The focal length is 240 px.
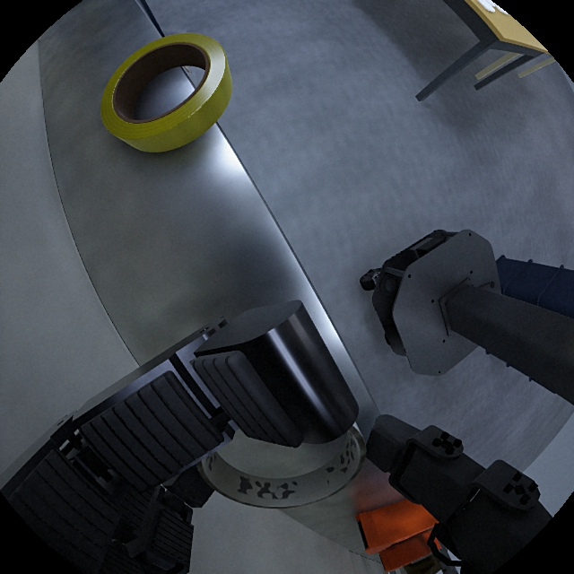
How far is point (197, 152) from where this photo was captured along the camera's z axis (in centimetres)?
15.6

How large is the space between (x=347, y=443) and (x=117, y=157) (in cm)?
27.0

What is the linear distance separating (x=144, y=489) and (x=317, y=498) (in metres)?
0.109

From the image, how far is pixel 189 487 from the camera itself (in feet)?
0.286

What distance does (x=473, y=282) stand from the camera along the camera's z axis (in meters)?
0.752

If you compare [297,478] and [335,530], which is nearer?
[297,478]

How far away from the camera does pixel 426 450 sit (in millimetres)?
71

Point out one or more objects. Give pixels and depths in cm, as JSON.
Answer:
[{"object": "empty tape roll", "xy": [215, 473], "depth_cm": 10.0}, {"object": "yellow tape roll", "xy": [183, 50], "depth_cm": 11.4}]

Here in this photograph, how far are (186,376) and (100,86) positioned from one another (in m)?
0.288

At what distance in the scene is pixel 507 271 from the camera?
1044 millimetres

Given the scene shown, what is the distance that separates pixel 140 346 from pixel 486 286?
1.112 metres

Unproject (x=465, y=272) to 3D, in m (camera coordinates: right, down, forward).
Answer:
(0.669, -0.056, 0.741)

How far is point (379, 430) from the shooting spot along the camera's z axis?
0.094 m

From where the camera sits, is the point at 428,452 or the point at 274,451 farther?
the point at 274,451

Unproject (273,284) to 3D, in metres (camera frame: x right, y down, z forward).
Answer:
(-0.010, -0.002, 0.179)

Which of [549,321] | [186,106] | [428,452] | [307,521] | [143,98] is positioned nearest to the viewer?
[428,452]

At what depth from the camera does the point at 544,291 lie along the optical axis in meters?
0.703

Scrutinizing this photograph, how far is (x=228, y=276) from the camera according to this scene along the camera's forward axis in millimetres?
176
